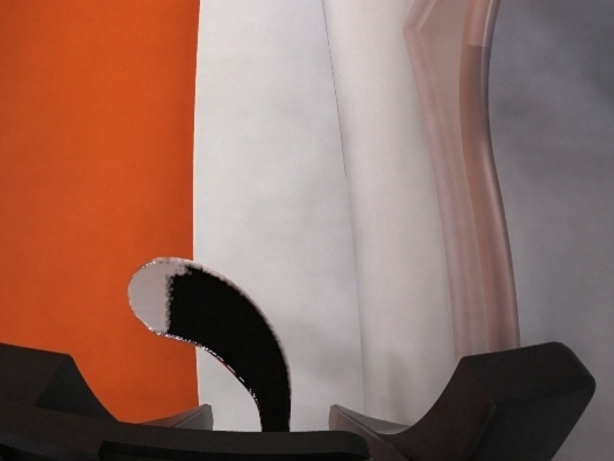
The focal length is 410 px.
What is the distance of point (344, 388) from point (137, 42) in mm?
302

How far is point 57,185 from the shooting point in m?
0.259

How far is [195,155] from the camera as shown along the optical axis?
0.858 feet

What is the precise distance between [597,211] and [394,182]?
3.63 inches

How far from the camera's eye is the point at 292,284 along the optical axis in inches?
9.95

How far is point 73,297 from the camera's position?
246mm

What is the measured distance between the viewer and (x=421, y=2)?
130mm

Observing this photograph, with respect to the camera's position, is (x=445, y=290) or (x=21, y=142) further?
(x=21, y=142)

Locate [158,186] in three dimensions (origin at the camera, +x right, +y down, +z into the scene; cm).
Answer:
(-10.2, -2.9, 27.0)

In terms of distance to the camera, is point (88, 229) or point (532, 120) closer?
point (532, 120)

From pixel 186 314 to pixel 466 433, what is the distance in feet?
0.346

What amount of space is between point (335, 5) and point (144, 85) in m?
0.156

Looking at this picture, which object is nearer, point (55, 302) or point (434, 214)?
point (434, 214)

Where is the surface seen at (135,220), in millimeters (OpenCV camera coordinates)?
(-116, -5, 263)

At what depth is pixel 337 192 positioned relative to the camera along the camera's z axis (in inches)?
10.60

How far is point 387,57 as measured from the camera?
7.00 inches

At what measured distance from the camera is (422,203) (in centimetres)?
15.6
